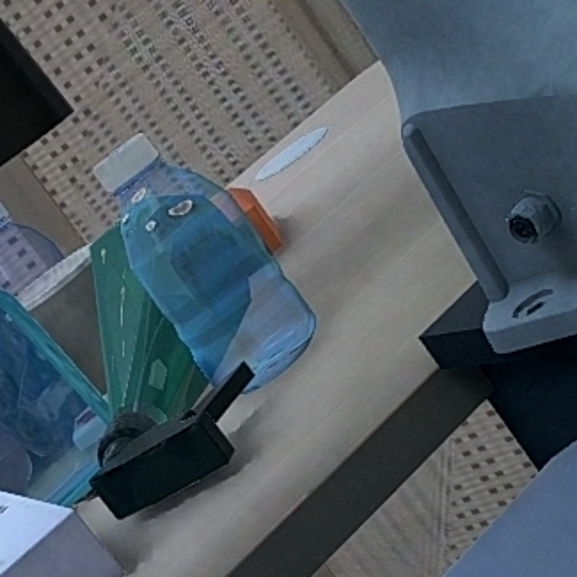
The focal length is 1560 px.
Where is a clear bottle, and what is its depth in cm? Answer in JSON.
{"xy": [226, 297], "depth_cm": 73.7}
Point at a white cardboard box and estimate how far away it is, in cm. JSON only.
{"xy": [2, 563], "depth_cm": 63.6}
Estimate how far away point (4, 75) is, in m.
0.686
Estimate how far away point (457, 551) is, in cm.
191.9
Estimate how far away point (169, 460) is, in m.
0.670
